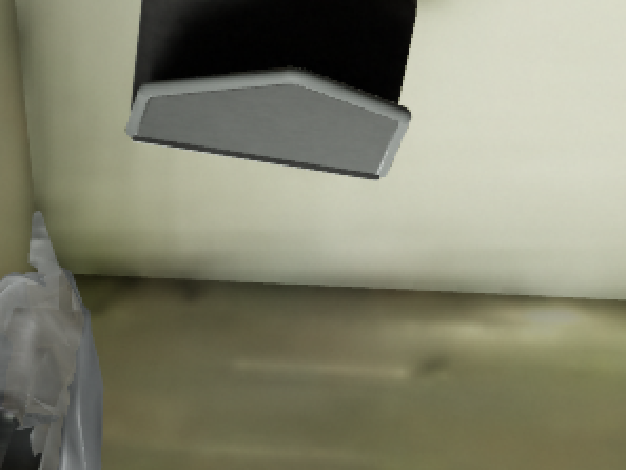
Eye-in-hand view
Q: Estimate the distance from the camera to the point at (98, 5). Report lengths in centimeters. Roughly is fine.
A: Approximately 46 centimetres.
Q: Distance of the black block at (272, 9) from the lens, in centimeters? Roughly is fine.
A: Approximately 37 centimetres.
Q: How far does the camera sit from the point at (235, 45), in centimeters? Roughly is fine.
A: Approximately 37 centimetres.
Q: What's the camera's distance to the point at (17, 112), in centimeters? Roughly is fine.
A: Approximately 47 centimetres.
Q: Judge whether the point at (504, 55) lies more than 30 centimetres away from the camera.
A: Yes.
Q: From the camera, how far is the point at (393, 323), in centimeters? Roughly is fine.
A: Approximately 49 centimetres.
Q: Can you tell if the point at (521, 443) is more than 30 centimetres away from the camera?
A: Yes.
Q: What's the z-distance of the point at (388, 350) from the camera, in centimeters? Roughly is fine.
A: Approximately 48 centimetres.
